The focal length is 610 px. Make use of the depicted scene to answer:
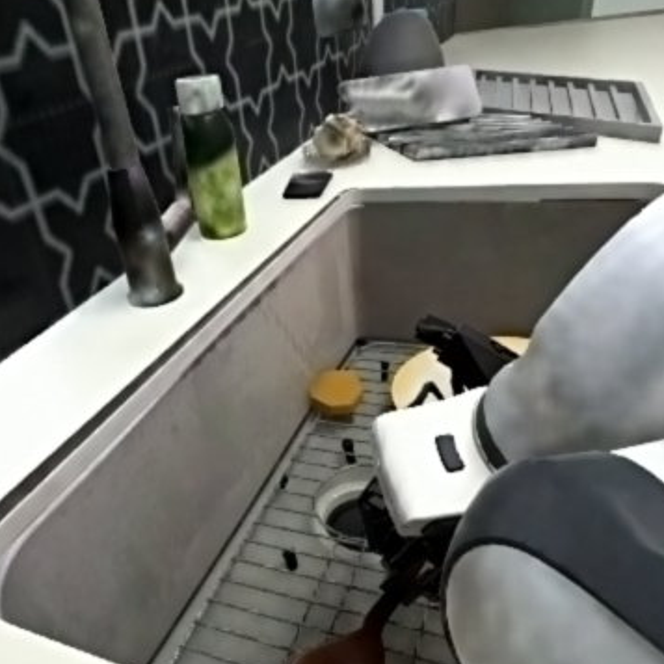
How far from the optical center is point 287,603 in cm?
55.8

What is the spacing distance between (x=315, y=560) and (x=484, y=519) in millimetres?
459

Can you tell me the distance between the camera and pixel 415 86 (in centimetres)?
106.2

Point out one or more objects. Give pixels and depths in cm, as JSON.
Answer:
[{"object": "orange scrubber", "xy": [346, 391], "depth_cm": 79.5}]

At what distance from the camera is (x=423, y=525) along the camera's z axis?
28.9cm

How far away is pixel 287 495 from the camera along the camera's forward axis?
2.277 ft

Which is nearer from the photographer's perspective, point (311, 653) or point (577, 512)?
point (577, 512)

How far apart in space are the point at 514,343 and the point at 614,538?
29.20 inches

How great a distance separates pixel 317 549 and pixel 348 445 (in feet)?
0.484

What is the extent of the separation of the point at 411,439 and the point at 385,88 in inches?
34.08

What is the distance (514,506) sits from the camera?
7.06 inches

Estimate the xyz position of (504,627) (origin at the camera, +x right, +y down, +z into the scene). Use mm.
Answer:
(49, 83, 167)

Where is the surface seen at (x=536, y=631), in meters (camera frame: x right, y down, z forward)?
(0.055, 0.080, 0.160)

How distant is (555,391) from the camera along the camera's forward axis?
262 mm

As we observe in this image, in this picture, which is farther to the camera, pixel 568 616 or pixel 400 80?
pixel 400 80

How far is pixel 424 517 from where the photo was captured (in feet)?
0.932

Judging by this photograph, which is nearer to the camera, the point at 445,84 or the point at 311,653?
the point at 311,653

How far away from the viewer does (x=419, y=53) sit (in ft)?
4.122
